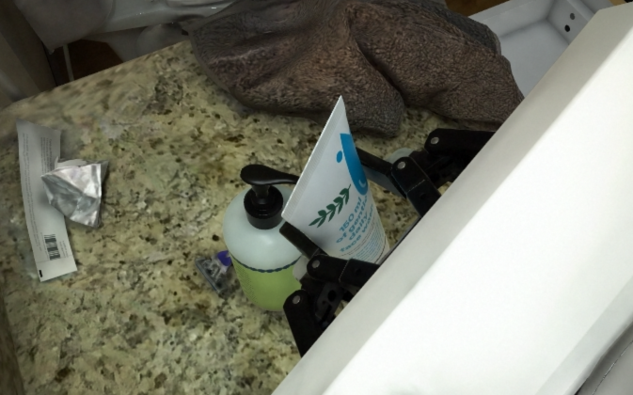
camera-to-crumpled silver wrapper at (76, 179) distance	53 cm
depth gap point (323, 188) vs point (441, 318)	14 cm
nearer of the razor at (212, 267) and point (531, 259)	point (531, 259)
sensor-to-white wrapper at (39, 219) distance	53 cm
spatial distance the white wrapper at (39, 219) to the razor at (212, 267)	18 cm
